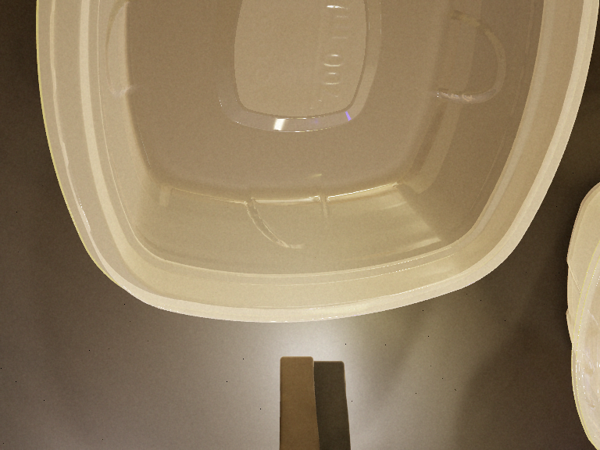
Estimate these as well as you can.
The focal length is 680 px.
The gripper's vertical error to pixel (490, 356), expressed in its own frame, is 133 millimetres down.
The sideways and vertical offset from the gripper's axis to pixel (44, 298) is 109 millimetres to the left and 58 millimetres down.
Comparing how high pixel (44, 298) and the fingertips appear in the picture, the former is higher.
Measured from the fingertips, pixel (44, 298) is 171 millimetres away.
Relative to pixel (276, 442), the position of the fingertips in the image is higher.
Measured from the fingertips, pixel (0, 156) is 163 millimetres away.
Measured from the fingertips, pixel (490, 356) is 238 millimetres away.
